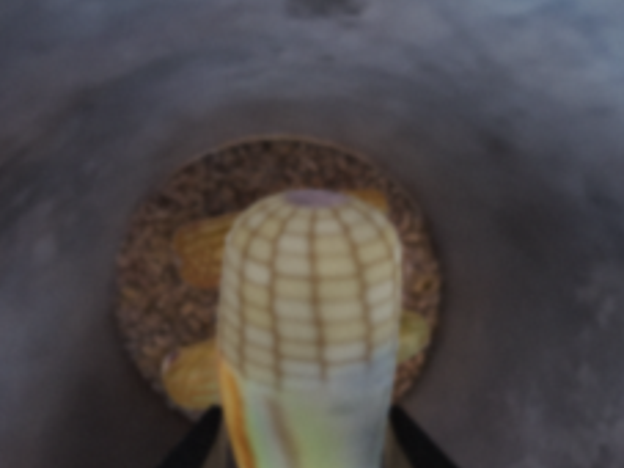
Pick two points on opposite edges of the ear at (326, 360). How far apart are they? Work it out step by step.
Real size ≈ 4.1 cm
Opposite edges: (217, 360), (395, 360)
Size in pixels = 395 - 217 = 178 px
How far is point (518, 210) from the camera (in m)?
0.228
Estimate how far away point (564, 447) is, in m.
0.196
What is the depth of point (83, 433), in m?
0.247
